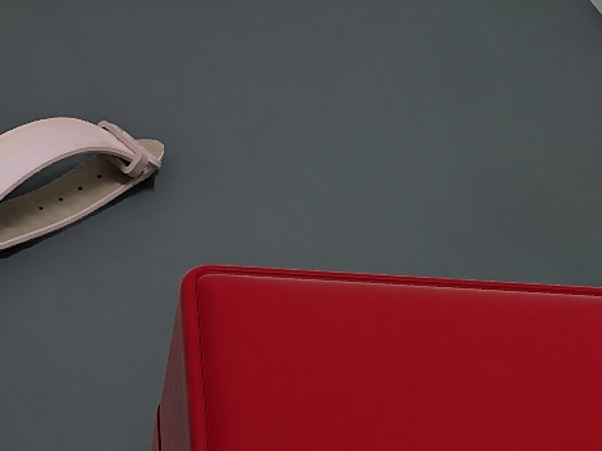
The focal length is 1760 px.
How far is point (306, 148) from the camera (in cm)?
50.2
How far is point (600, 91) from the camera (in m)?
0.555
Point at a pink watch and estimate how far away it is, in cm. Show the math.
Position in the image: (60, 211)
Endpoints: (52, 118), (88, 214)
Apparent span = √((88 - 52)² + (214 - 118)²) = 103 px
Real span ≈ 2.7 cm
Depth = focal length · real span / apparent span = 1760 · 2.7 / 103 = 46.1 cm
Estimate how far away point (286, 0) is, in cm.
55.4
